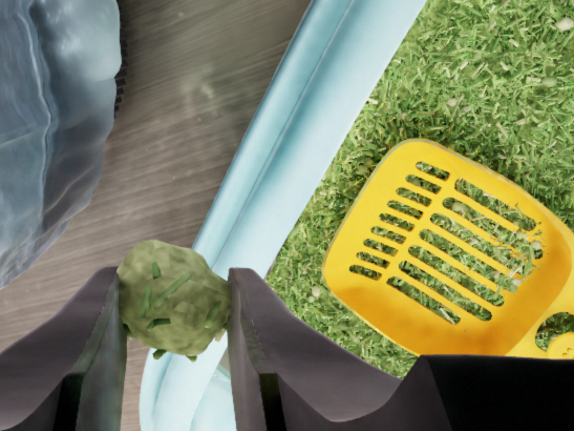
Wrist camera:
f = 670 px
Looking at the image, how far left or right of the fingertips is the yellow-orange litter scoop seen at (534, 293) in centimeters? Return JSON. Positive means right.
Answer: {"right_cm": 18}
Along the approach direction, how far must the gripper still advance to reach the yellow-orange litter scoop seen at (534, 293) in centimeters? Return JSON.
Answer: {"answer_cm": 10}
